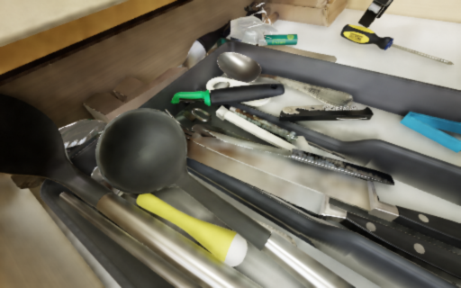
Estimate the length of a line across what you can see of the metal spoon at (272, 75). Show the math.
True size ≈ 22.2 cm
Edges: (217, 61), (352, 97)
Size in the image = √((352 − 217)² + (97 − 61)²) = 140 px
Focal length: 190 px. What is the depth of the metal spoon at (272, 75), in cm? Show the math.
Depth = focal length × true size / size in the image = 190 × 22.2 / 140 = 30.1 cm
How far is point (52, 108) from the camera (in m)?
0.246
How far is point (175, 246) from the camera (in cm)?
14.0
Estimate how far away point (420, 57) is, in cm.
35.5
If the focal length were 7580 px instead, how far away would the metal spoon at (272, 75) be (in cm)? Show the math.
Depth = focal length × true size / size in the image = 7580 × 22.2 / 140 = 1202.0 cm
